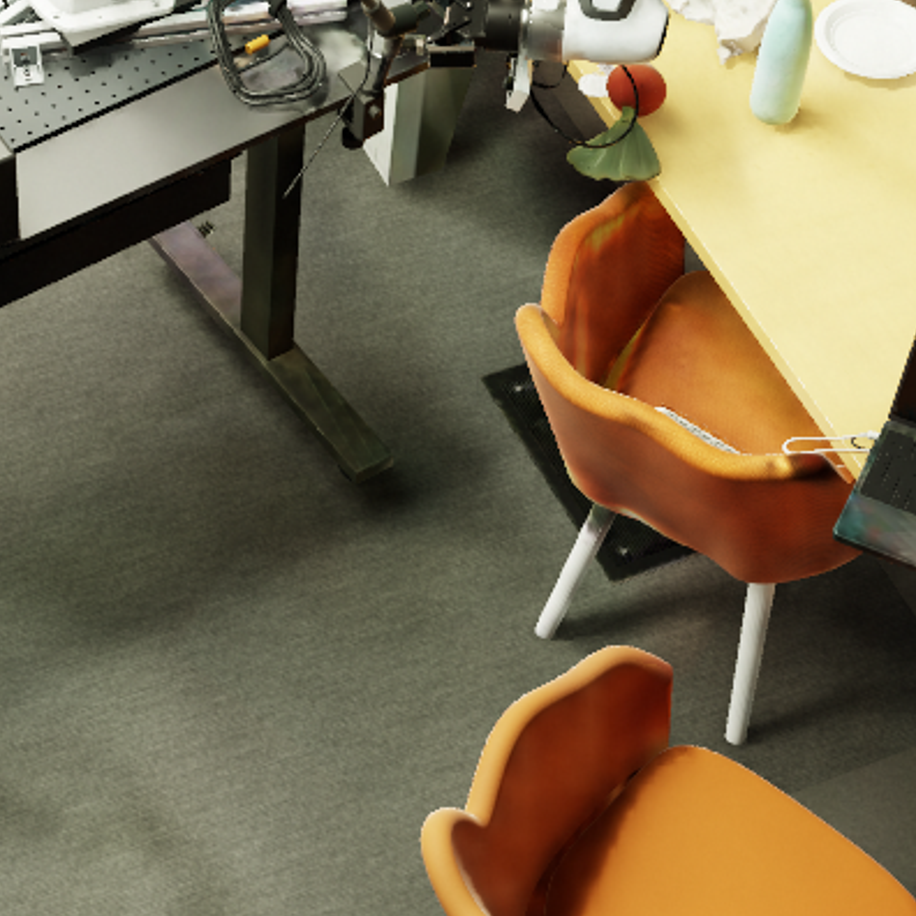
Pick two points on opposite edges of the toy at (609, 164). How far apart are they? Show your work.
Actual size ≈ 9.9 cm
Edge pixels: (584, 175), (651, 147)
Size in the image = sqrt((651 - 584)^2 + (175 - 147)^2) = 73 px
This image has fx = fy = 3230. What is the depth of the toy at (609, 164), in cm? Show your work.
Depth = focal length * actual size / size in the image = 3230 * 9.9 / 73 = 438.0 cm
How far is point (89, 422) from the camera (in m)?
5.036
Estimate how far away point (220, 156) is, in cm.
415.3
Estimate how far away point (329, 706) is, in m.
4.718
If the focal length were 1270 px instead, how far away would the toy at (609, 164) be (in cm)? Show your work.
Depth = focal length * actual size / size in the image = 1270 * 9.9 / 73 = 172.2 cm
